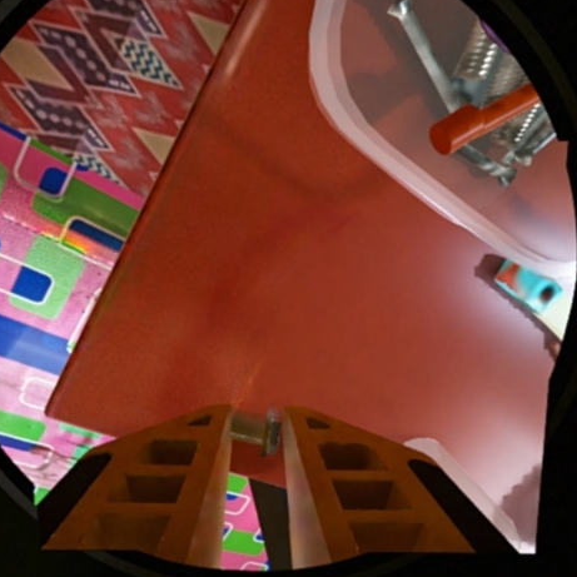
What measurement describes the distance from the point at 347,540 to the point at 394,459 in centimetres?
2.5

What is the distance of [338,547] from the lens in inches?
1.95

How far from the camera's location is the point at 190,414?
0.288 feet

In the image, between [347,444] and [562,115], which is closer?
[562,115]

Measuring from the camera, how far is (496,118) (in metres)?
0.123

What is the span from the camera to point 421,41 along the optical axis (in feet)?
0.403

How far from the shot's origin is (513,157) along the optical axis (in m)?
0.144

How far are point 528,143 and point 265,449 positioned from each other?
135 millimetres

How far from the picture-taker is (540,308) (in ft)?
0.565

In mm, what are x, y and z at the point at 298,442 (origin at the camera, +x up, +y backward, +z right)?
(-32, -77, 1)

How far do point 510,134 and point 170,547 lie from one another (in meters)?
0.148

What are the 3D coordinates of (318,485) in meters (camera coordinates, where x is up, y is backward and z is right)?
(-0.033, -0.063, 0.005)

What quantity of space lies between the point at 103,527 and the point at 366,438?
2.03 inches

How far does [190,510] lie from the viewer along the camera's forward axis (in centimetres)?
5.5

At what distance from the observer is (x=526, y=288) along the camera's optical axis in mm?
166

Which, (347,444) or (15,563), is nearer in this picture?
(15,563)
